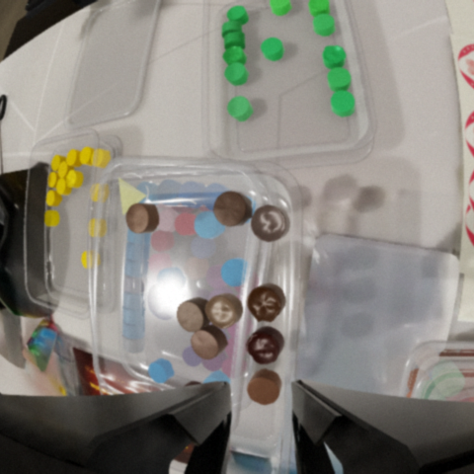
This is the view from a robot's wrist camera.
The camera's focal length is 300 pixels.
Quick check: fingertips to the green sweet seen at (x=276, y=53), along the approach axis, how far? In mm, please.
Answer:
112mm or so.
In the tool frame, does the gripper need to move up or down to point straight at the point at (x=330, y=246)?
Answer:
In the gripper frame, the vertical direction toward the point at (x=330, y=246) is up.
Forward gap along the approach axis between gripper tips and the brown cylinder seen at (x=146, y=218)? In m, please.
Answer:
About 0.067m along the axis.
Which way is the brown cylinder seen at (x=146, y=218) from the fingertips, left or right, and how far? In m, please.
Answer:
For the brown cylinder seen at (x=146, y=218): 0.067m to the left.
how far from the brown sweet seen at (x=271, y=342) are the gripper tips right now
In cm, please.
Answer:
Approximately 5.4cm.
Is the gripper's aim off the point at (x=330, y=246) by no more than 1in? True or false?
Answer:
false
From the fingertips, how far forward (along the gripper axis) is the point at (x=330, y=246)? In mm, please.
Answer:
About 120mm, forward only.
